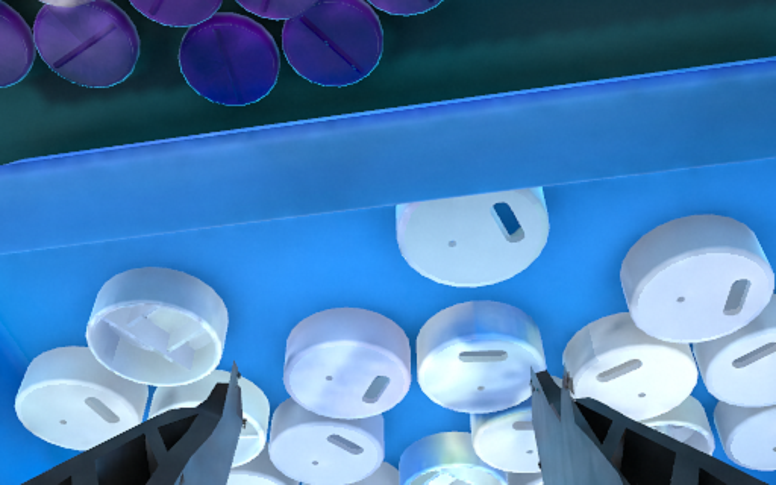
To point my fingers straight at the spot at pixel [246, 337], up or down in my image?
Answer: down
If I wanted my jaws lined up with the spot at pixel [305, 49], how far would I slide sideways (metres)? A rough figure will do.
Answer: 0.01 to the left
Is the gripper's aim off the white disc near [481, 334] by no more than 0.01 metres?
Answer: No.
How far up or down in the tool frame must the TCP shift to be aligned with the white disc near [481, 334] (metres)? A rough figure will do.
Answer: 0.02 down
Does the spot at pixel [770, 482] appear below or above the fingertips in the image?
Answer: Below.
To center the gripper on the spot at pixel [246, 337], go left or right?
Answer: left
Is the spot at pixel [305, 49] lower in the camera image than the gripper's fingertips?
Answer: No.
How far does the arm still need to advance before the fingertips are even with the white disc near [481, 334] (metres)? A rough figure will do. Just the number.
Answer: 0.04
